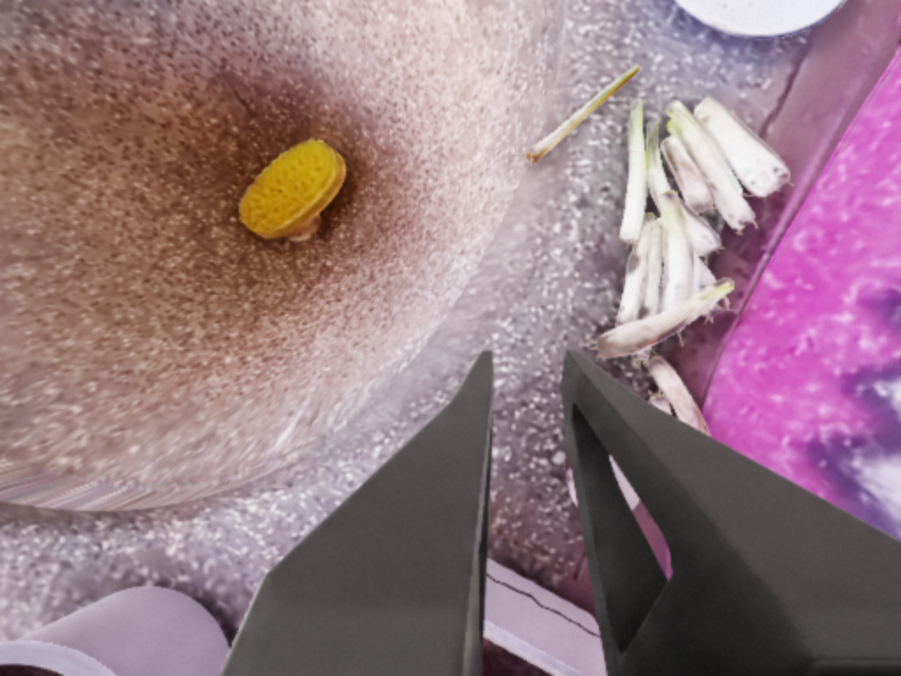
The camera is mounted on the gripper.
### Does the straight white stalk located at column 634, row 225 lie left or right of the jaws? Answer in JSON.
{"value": "right"}

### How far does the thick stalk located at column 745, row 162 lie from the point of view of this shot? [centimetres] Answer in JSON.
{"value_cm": 18.5}

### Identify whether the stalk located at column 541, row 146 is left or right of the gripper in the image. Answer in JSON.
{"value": "right"}

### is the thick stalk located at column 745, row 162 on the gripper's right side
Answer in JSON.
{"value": true}

